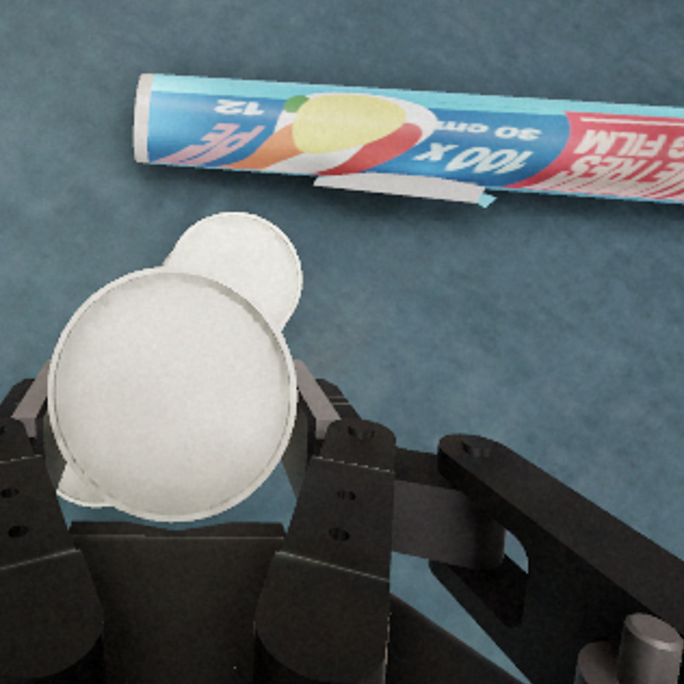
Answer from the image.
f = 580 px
distance camera point (180, 596)
A rough figure will do. 7 cm, roughly.
How far does the camera sit from point (436, 412)? A rough figure will do. Approximately 33 cm.
Camera-to-point (72, 405) range? A rough figure will do. Roughly 12 cm.
Judging from the image, how far is point (436, 412) from point (72, 405)? A rough figure will do. My estimate is 24 cm.
How far off is point (572, 332) from whoever took this picture? A rough figure will do. Maybe 35 cm.
When you look at this picture and think about how far things are from the camera, which would you say is nearer, point (572, 388) or point (159, 273)? Point (159, 273), I think.
